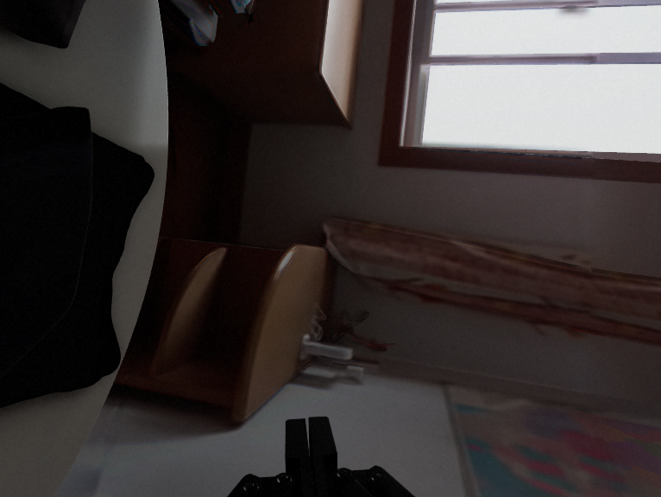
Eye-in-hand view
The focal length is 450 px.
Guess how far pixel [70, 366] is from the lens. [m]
Roughly 0.373 metres.
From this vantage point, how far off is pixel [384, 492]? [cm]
About 13.6 centimetres.
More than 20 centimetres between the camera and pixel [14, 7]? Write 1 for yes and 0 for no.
1
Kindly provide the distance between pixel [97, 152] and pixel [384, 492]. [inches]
That's roughly 14.2 inches.
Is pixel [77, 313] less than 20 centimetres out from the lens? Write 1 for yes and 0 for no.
0
